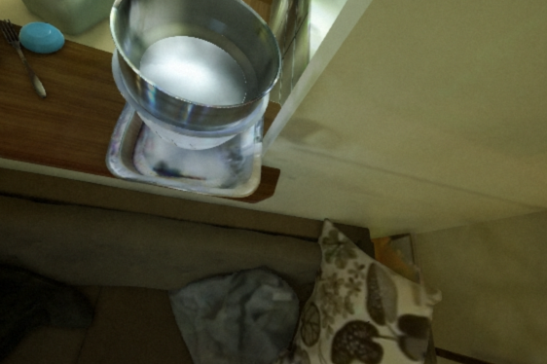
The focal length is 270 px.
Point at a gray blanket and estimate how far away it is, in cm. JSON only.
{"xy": [238, 323], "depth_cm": 90.8}
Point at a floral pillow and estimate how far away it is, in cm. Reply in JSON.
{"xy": [332, 344], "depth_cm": 80.7}
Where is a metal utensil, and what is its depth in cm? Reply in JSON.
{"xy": [38, 87], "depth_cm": 49.2}
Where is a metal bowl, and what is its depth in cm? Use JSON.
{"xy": [176, 31], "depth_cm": 49.0}
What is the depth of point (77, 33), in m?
0.721
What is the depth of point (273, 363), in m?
0.924
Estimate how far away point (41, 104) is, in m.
0.485
